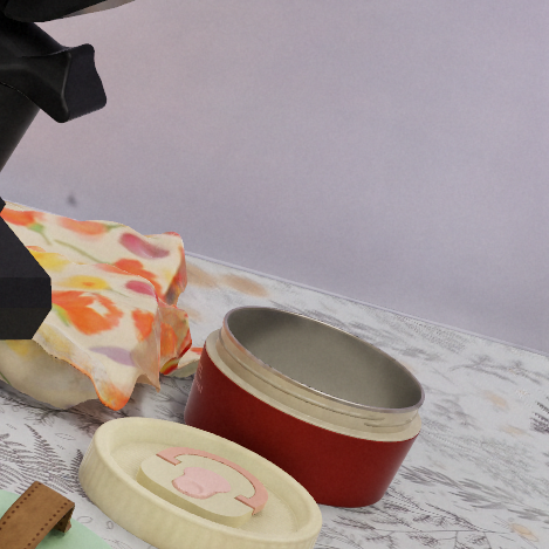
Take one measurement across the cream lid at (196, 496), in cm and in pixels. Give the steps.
Real size ≈ 11.6 cm
Edges: (86, 450), (314, 545)
Size in pixels = √((314 − 86)² + (545 − 450)²) = 247 px
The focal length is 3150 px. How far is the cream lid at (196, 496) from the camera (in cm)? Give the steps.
Distance from the camera = focal length × real size ÷ size in pixels = 3150 × 11.6 ÷ 247 = 147.9 cm
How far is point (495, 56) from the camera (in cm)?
189.6
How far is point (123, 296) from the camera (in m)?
1.585
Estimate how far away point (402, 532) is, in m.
1.581
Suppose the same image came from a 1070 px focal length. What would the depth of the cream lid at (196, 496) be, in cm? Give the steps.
Distance from the camera = focal length × real size ÷ size in pixels = 1070 × 11.6 ÷ 247 = 50.3 cm
